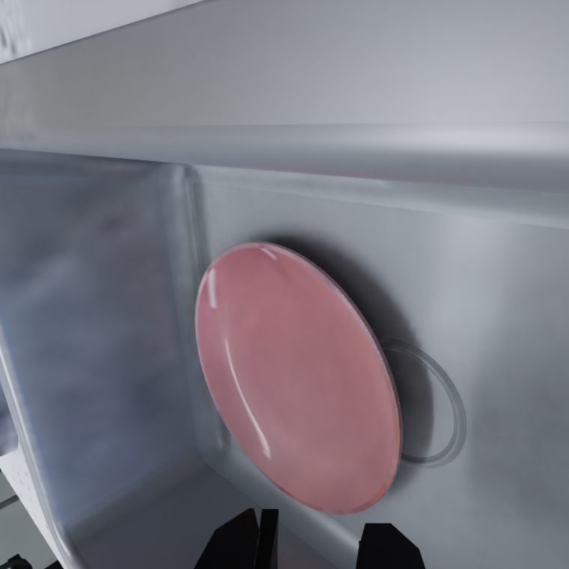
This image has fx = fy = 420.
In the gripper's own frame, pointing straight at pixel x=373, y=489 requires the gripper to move down.
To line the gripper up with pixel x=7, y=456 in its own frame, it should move 0.17 m left and 0.08 m down.
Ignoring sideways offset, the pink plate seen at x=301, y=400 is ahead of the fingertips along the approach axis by 0.06 m.
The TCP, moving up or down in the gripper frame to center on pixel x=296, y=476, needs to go 0.04 m down.
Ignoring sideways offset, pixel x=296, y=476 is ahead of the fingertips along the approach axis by 0.06 m.
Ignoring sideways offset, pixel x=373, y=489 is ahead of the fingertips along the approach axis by 0.04 m.
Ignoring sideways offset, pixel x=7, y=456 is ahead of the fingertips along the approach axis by 0.12 m.
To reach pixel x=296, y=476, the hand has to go left.
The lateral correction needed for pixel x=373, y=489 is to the right.
